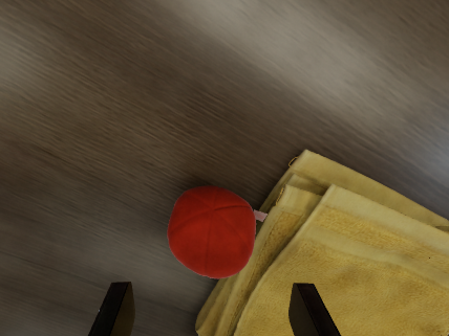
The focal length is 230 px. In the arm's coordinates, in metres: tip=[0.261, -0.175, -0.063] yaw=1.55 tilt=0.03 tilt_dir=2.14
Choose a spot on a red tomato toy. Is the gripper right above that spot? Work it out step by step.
Red tomato toy: pixel (213, 219)
Where the gripper would land: (209, 262)
Offset right in the image ≈ 0.002 m
Offset up in the image ≈ 0.020 m
Image right, in the arm's axes = (cos(yaw), sin(yaw)) = (cos(1.55), sin(1.55)) = (0.021, 1.000)
Image up, in the arm's axes = (-sin(yaw), cos(yaw)) = (-1.000, 0.021)
Move = offset right × image right + offset up × image up = 0.002 × (0.021, 1.000) + 0.020 × (-1.000, 0.021) = (-0.020, 0.002) m
Target = tip + move = (0.261, -0.175) + (-0.020, 0.002) = (0.241, -0.173) m
Distance to move = √((-0.020)² + 0.002²) = 0.02010 m
Lined up (within 0.02 m)? 0.02010 ≥ 0.02, so no
